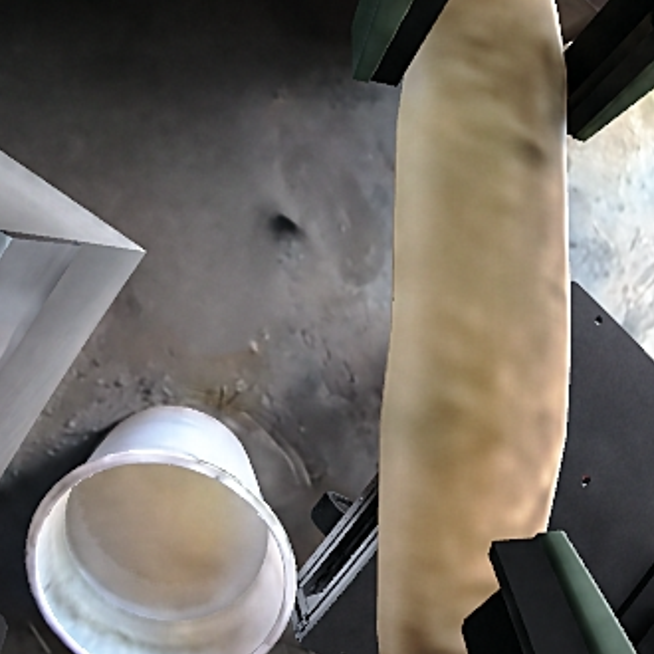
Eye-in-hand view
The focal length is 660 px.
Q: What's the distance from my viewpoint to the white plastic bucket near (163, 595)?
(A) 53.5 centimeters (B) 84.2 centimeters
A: (B)
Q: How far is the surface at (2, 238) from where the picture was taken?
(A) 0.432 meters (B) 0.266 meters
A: (B)
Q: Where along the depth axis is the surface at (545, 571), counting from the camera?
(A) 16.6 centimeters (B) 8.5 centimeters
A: (B)
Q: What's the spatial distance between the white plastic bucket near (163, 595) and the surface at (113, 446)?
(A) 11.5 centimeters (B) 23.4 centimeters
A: (B)
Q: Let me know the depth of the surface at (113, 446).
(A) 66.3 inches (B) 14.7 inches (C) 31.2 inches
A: (C)
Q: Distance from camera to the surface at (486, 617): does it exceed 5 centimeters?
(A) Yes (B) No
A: (A)
